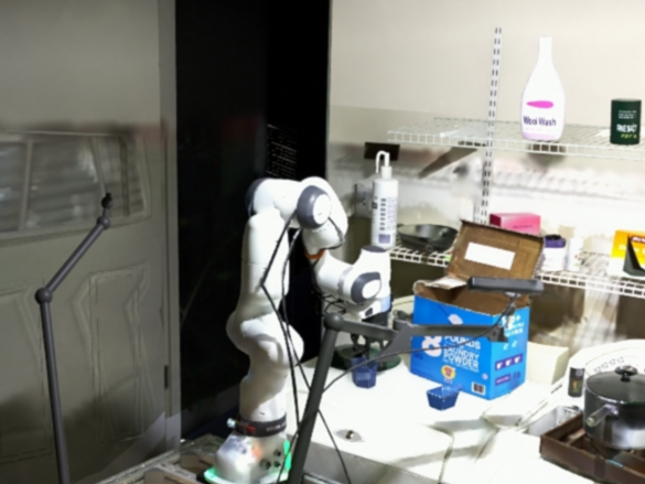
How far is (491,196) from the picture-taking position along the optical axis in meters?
3.33

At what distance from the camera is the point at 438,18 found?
10.842 ft

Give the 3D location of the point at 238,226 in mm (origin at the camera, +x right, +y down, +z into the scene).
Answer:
(-387, -71, 4732)

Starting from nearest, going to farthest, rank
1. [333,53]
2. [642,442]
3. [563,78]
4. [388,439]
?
[642,442] < [388,439] < [563,78] < [333,53]

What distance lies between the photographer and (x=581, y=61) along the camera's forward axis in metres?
3.10

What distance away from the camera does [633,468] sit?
235.9 centimetres

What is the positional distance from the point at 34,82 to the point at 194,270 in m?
1.13

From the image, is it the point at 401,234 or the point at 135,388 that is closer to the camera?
the point at 401,234

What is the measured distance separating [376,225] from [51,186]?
4.446 ft

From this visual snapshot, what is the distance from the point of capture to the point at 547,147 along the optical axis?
320.2 cm

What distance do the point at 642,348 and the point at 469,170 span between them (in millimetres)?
854

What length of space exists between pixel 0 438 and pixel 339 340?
137.8 centimetres

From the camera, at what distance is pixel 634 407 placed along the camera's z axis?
7.662ft

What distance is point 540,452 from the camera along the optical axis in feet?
8.07

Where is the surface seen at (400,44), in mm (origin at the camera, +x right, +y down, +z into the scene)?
(257, -648, 3387)

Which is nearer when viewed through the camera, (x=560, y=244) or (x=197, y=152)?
(x=560, y=244)

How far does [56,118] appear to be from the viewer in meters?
3.78
